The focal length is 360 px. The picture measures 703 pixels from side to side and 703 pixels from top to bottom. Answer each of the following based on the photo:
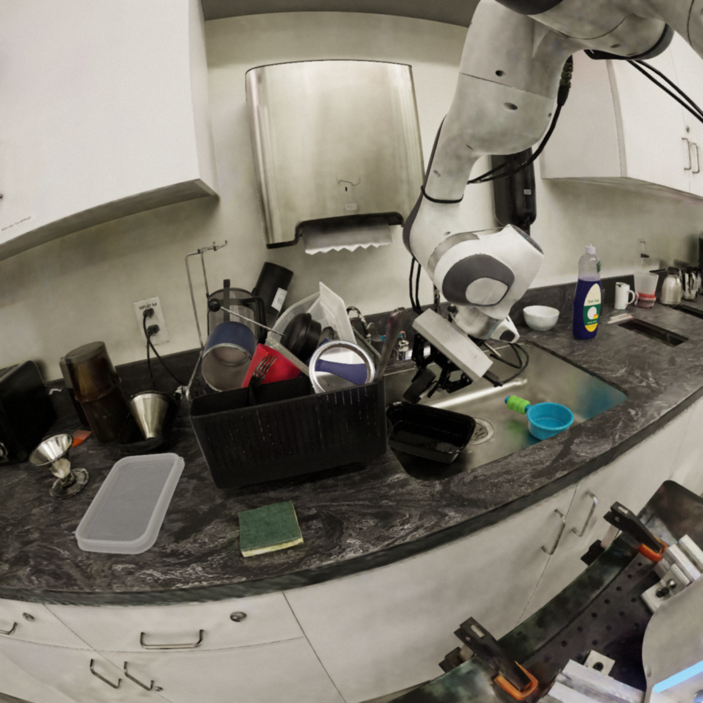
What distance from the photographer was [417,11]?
646mm

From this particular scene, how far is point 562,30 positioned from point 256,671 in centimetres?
97.7

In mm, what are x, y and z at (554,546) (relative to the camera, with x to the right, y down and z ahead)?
(352, 339, 495)

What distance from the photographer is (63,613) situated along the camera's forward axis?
322 millimetres

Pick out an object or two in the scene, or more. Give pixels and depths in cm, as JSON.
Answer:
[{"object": "silver conical container", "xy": [48, 458], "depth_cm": 49.9}, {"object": "metal cone filter", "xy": [154, 413], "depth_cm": 63.6}, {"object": "translucent plastic container lid", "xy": [134, 513], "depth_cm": 45.8}, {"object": "utensil caddy", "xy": [272, 418], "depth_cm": 44.2}]

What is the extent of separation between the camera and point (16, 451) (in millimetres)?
553

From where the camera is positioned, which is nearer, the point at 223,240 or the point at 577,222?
the point at 223,240

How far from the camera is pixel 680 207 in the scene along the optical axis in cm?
119.1

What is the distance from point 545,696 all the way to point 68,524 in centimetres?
68.1

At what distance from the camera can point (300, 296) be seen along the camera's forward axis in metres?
0.882

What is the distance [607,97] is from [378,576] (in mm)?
1147

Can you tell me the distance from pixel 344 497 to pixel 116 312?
2.320ft

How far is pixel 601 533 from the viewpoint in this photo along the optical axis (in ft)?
2.033

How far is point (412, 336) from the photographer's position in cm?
98.1

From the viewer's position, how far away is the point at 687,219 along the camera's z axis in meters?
1.234

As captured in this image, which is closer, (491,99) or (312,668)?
(491,99)

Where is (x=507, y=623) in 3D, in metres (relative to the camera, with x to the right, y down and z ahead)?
(0.386, 0.670, 0.656)

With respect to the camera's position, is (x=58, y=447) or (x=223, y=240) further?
(x=223, y=240)
